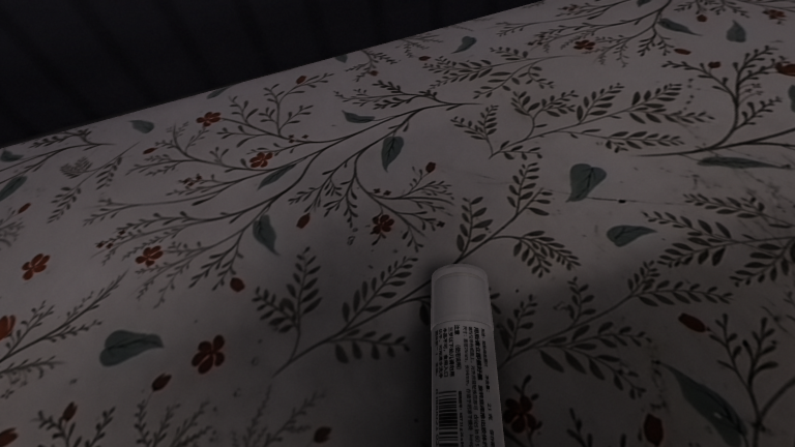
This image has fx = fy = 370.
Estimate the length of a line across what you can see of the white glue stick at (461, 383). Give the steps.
Actual size: about 2.4 cm
Edge pixels: (431, 383), (497, 383)
Size in pixels = 497 - 431 = 66 px
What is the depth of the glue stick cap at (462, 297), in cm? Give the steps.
Actual size: about 2.4 cm
Edge pixels: (431, 297), (489, 297)
Size in pixels = 489 - 431 = 58 px
Distance = focal length * actual size / size in pixels = 370 * 2.4 / 58 = 15.3 cm
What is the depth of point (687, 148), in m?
0.21
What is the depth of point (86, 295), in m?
0.20
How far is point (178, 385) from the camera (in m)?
0.17
